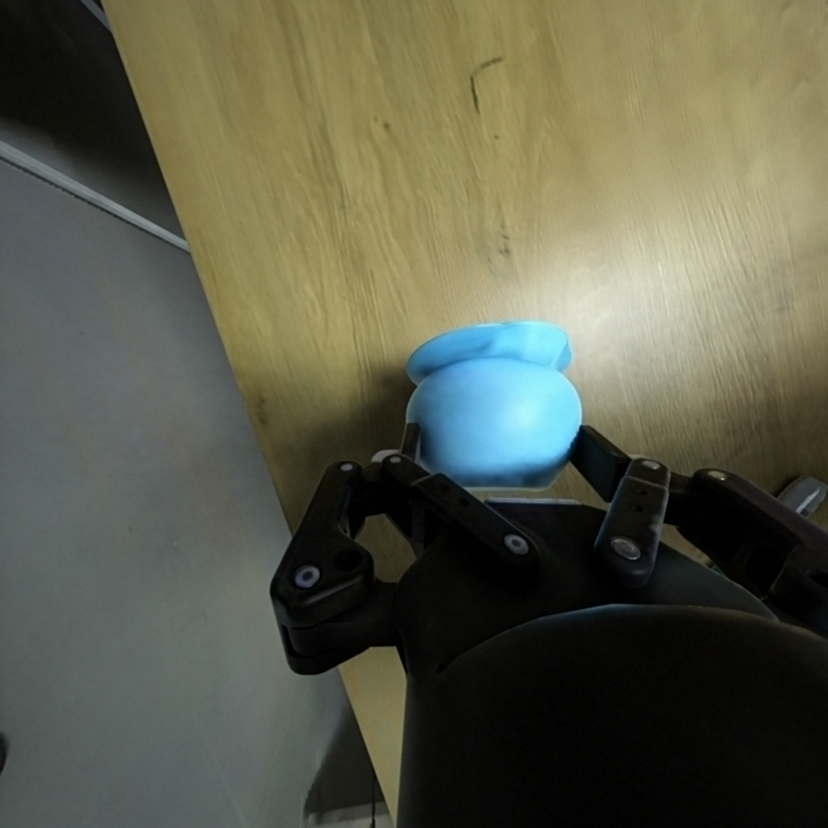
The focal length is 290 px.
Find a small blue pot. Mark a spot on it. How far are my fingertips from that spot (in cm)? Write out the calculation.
Where the fingertips would meet: at (492, 432), depth ≈ 17.0 cm
Small blue pot: at (525, 429), depth ≈ 13.1 cm
Ahead = object depth − fingertip depth = 13.1 − 17.0 = -3.9 cm
Right of the fingertips ≈ 0.5 cm
Down from the fingertips ≈ -0.3 cm
Straight-line distance = √(ahead² + right² + down²) = √((-3.9)² + 0.5² + (-0.3)²) = 3.9 cm
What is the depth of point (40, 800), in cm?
31.4
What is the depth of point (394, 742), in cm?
30.9
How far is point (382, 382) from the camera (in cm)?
25.9
